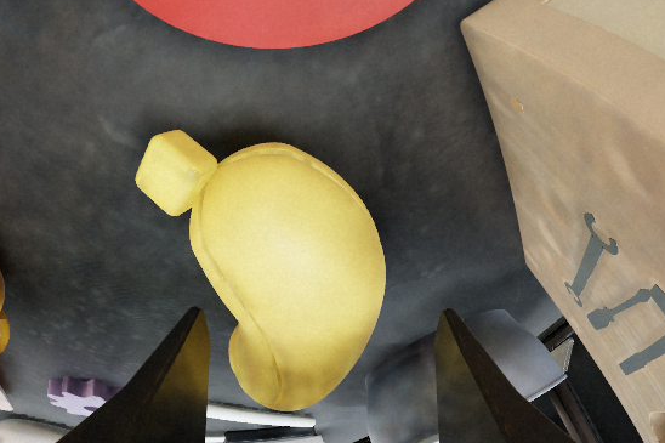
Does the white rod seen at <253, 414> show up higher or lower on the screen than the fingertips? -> lower
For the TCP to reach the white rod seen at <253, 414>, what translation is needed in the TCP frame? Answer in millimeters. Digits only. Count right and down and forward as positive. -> -43, 127, 58
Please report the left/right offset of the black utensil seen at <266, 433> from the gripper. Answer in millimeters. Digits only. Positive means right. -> -46
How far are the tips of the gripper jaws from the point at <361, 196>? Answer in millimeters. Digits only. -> 34
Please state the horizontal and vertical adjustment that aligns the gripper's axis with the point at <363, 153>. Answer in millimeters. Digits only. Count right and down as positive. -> 9, -39
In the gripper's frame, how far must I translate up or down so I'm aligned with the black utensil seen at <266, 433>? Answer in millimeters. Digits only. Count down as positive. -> 191
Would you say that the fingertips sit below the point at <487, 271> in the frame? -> yes
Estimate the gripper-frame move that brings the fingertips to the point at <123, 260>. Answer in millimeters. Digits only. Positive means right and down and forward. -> -51, -14, 5
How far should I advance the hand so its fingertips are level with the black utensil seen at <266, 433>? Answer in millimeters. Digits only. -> 82
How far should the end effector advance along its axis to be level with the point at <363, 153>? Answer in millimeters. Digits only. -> 13
